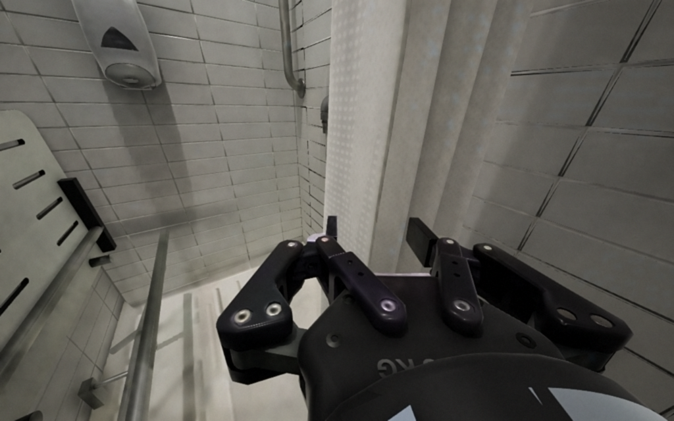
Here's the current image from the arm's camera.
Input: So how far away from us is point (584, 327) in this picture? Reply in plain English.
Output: Looking through the camera, point (584, 327) is about 6.9 cm away.
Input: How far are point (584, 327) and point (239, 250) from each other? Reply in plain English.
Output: The real-world distance between point (584, 327) and point (239, 250) is approximately 135.1 cm.
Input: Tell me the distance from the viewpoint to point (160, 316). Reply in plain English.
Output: The photo places point (160, 316) at a depth of 101.8 cm.
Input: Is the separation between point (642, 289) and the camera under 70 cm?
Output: yep
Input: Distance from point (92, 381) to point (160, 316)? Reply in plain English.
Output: The distance separating point (160, 316) and point (92, 381) is roughly 39.3 cm.
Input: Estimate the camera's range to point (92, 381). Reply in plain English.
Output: Looking through the camera, point (92, 381) is about 64.1 cm away.
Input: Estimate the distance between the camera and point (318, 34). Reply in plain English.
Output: The camera sees point (318, 34) at a depth of 75.2 cm.
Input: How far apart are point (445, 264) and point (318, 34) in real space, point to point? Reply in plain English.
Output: The distance of point (445, 264) from point (318, 34) is about 94.8 cm.
